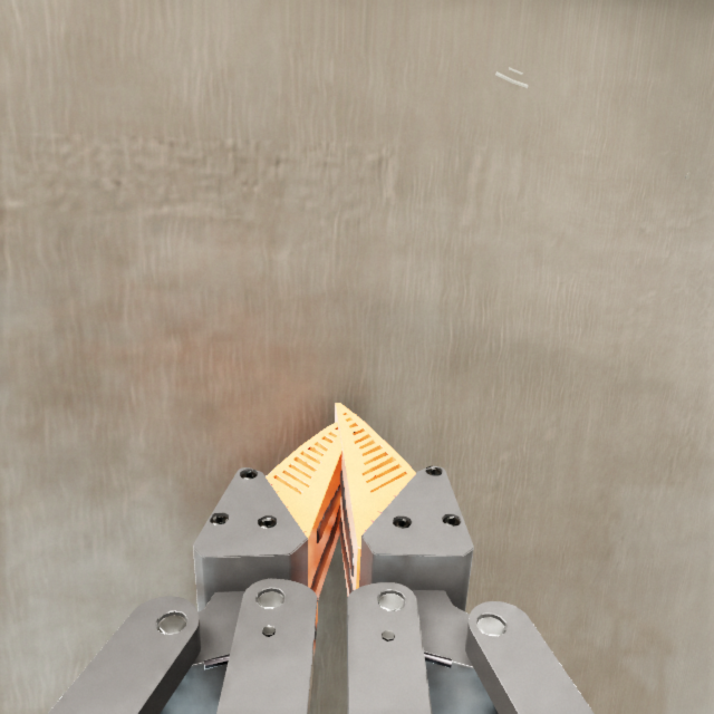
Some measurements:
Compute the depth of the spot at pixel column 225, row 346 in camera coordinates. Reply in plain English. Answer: From the lens, the spot at pixel column 225, row 346 is about 17.9 cm away.
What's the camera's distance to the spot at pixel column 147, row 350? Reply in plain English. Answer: The depth of the spot at pixel column 147, row 350 is 16.8 cm.
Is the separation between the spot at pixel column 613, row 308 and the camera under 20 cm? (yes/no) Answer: no
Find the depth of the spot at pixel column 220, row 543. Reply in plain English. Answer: The estimated depth of the spot at pixel column 220, row 543 from the camera is 13.8 cm.
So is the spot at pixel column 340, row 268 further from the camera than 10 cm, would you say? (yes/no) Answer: yes
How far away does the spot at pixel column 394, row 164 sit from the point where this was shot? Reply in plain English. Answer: Along the camera's viewing axis, the spot at pixel column 394, row 164 is 19.1 cm out.
